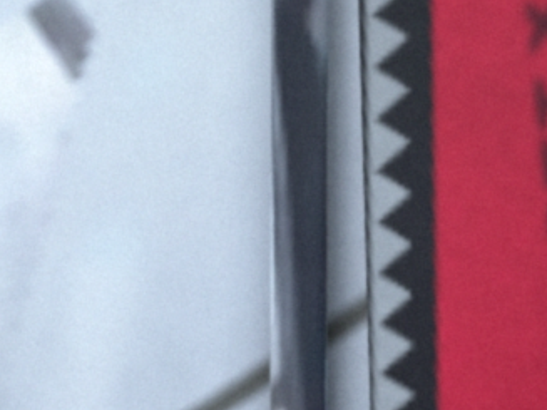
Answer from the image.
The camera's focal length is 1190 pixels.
Measured from the camera, pixel column 425, row 104 is 20.0 cm away.
Taking depth into account, pixel column 516, row 102 and pixel column 363, row 136 are 2.6 cm apart.
Taking depth into account, pixel column 425, row 104 and pixel column 482, row 317 are 3.7 cm apart.
From where the picture was taken, pixel column 472, row 169 is about 20.0 cm away.
The distance between the lens and pixel column 482, row 317 is 20.2 cm.
